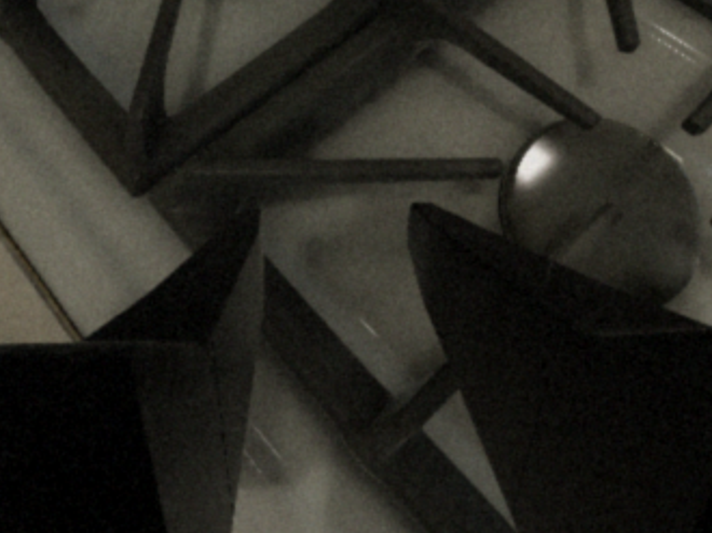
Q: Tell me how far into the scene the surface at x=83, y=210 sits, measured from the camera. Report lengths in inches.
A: About 7 in
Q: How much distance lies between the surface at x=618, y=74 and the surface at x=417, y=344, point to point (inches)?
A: About 6 in
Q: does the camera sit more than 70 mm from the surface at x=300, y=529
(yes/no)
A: Yes
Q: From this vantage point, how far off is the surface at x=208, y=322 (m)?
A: About 0.06 m
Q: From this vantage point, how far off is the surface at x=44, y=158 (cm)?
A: About 17 cm
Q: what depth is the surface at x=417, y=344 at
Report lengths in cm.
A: About 20 cm
